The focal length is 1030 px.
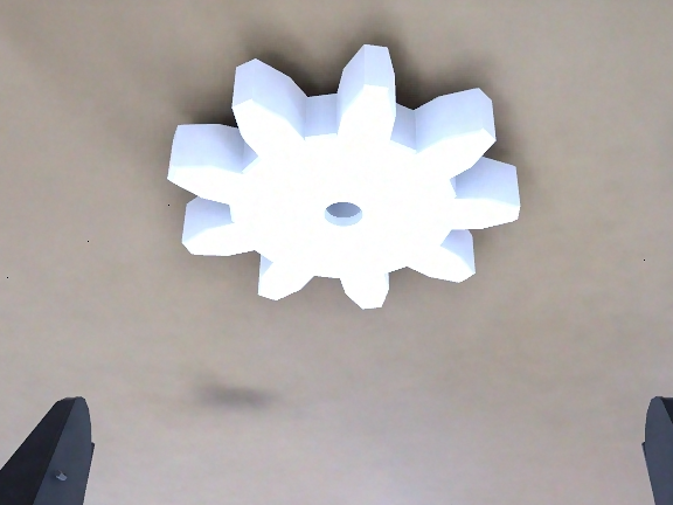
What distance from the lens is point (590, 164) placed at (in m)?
0.103

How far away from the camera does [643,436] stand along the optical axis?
5.92 inches

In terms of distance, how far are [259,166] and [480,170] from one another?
0.83 inches

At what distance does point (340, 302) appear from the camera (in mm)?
123

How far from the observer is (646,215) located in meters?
0.109

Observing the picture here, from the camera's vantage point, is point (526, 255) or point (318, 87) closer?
point (318, 87)

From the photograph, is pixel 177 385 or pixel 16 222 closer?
pixel 16 222

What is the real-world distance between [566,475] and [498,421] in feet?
0.073

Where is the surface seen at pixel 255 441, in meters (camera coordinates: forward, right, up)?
(0.153, -0.012, -0.028)

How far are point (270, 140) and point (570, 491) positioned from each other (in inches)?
3.98

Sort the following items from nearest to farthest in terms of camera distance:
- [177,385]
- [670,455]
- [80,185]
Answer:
[670,455] → [80,185] → [177,385]

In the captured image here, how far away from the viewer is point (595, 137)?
0.100 m

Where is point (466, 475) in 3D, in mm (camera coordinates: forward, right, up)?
(162, 21, -35)

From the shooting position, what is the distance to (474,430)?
5.89 inches

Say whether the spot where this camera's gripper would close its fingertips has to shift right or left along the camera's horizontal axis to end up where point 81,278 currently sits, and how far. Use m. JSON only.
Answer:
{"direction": "left", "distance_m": 0.033}

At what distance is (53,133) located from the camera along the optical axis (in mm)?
101

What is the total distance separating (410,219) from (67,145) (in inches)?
1.36

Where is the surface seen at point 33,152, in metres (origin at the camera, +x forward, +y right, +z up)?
(0.103, -0.030, 0.010)

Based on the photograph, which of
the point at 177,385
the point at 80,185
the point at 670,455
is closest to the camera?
the point at 670,455

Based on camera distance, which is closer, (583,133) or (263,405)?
(583,133)

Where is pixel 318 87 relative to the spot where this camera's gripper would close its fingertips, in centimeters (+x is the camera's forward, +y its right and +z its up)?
(0.3, -0.5, 3.0)

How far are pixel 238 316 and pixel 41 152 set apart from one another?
3.4 centimetres

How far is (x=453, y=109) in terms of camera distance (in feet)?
0.296

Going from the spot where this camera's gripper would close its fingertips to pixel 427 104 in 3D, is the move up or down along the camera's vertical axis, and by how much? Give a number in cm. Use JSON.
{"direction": "up", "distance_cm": 2.8}

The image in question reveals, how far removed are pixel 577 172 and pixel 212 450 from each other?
0.254ft

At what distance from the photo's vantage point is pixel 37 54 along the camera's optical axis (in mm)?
92

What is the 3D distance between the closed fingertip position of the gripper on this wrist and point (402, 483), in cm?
7.6
